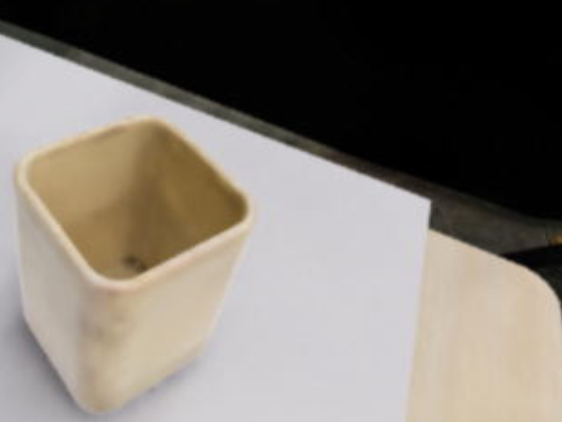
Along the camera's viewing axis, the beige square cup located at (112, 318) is nineteen centimetres out.
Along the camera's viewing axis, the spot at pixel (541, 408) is thirty-seven centimetres out.
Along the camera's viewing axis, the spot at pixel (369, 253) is thirty-nine centimetres out.
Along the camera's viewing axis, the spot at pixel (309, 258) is thirty-seven centimetres out.
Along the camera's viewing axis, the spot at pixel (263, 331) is thirty-two centimetres out.
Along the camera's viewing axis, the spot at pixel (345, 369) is thirty-two centimetres out.
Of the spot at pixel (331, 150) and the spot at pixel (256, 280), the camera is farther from the spot at pixel (331, 150).
